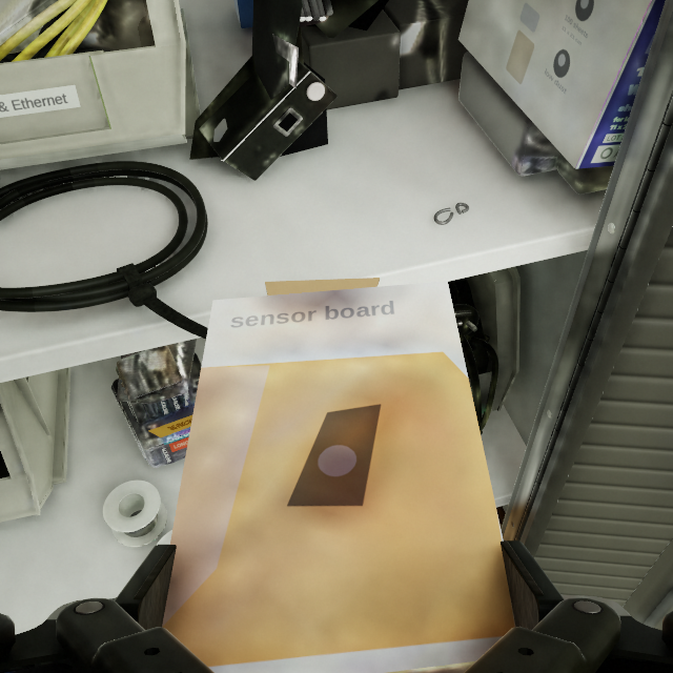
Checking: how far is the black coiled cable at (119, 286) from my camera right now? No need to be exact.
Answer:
Its depth is about 36 cm.
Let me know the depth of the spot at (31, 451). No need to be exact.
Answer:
It's roughly 63 cm from the lens.
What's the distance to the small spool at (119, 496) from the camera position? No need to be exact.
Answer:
Looks like 62 cm.
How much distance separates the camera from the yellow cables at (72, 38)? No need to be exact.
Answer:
It's 40 cm away.
